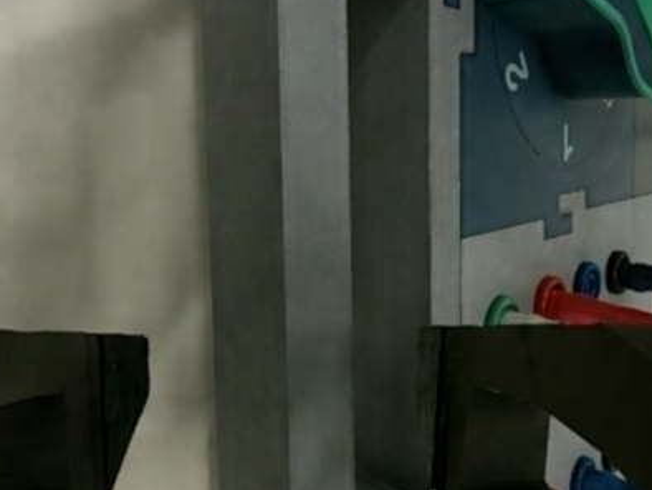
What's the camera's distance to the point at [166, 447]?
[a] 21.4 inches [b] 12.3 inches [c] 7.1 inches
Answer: c
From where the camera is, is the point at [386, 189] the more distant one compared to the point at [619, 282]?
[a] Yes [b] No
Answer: b
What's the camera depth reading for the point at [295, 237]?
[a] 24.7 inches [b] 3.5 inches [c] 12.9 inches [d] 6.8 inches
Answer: b
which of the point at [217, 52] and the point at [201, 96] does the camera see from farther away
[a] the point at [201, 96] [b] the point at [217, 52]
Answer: a
